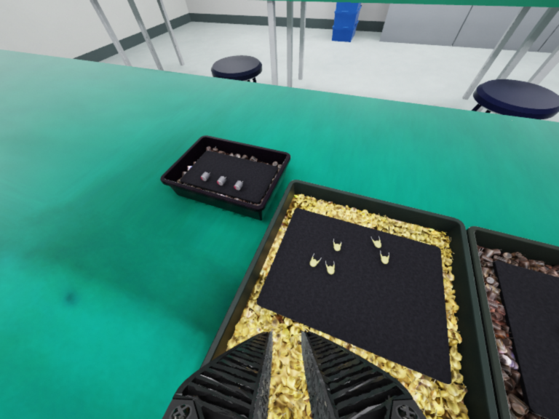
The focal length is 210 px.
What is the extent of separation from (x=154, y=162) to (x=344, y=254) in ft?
1.021

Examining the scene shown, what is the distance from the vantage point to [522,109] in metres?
0.890

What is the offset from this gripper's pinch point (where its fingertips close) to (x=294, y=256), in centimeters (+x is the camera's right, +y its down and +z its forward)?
(1.0, -2.4, 8.8)

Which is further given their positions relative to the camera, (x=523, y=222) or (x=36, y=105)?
(x=36, y=105)

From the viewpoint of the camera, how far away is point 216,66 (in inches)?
51.02

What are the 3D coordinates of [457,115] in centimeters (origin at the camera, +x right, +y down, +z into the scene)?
(32.2, -17.0, 37.1)

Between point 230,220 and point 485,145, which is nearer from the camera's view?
point 230,220

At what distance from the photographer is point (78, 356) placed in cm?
17.4

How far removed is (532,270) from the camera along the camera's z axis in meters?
0.181

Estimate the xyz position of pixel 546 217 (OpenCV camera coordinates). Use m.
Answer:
(0.309, 0.010, 0.238)

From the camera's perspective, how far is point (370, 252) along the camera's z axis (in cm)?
19.7

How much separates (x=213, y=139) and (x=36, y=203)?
25.6 cm

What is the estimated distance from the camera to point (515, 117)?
1.181 ft

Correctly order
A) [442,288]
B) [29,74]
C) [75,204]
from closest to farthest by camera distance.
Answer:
[442,288] → [75,204] → [29,74]

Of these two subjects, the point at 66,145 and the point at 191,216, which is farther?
the point at 66,145

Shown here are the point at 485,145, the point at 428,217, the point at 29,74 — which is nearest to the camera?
the point at 428,217

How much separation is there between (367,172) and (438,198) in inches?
3.63

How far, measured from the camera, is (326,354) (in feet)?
0.272

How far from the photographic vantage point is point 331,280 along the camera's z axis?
18.3 centimetres

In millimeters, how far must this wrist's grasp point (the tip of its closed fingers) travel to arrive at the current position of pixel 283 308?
62

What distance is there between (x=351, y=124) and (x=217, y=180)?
263 mm

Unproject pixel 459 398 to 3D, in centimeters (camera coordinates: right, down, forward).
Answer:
(11.8, 12.4, 13.5)

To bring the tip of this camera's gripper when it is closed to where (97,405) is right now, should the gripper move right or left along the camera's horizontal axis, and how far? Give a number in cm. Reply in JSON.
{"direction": "left", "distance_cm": 14.2}

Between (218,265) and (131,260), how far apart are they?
0.099m

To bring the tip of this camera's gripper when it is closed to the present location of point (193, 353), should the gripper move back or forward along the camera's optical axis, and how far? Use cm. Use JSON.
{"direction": "forward", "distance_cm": 6.3}

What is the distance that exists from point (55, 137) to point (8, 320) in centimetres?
33.8

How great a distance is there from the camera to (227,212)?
260 millimetres
